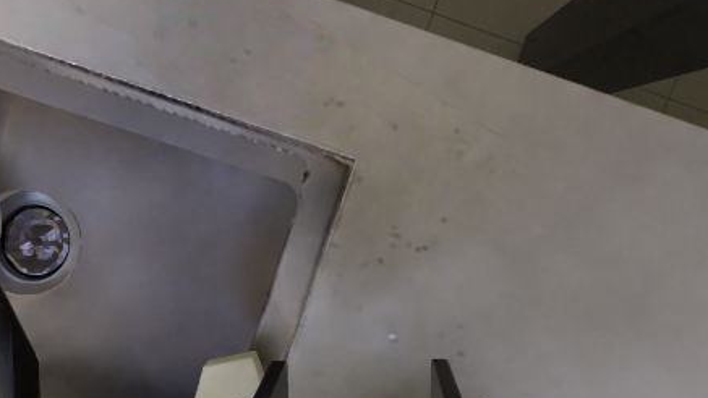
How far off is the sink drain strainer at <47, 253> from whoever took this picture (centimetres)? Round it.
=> 46 cm
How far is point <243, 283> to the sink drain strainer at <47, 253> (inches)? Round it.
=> 8 in
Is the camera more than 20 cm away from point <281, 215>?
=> Yes
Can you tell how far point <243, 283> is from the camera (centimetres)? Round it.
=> 44 cm
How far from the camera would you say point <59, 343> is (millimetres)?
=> 458 mm
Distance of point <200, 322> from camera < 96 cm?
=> Yes
